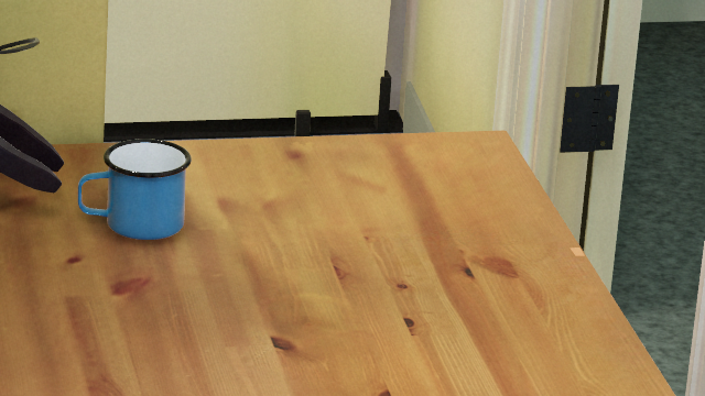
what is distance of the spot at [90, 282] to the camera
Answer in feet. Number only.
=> 9.2
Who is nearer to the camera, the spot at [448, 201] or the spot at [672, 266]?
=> spot at [448, 201]
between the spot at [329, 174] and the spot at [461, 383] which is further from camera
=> spot at [329, 174]
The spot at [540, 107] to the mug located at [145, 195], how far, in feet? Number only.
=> 4.8
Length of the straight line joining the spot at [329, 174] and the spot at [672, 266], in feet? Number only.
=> 5.4
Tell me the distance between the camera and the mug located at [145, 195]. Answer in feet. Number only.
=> 9.4
